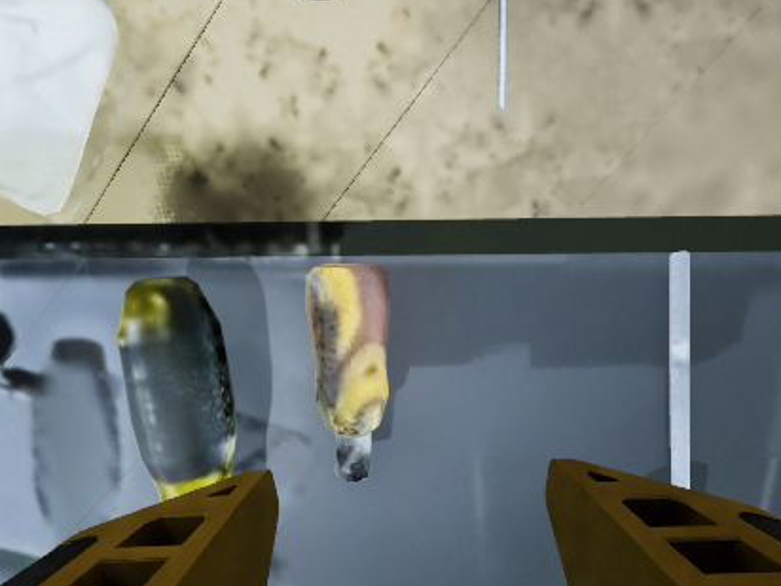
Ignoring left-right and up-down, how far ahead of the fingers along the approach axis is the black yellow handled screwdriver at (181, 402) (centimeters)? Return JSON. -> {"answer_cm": 4.0}
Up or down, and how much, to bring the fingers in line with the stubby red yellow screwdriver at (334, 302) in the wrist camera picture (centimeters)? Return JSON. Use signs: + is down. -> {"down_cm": -2.8}
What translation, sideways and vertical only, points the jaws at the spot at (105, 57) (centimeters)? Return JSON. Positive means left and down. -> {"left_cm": 19.7, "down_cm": -12.6}
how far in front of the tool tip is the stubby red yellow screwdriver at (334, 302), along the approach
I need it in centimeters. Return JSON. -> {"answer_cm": 4.6}
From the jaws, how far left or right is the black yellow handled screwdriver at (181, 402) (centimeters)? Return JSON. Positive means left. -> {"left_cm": 7.8}
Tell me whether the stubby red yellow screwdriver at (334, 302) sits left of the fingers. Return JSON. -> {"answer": true}
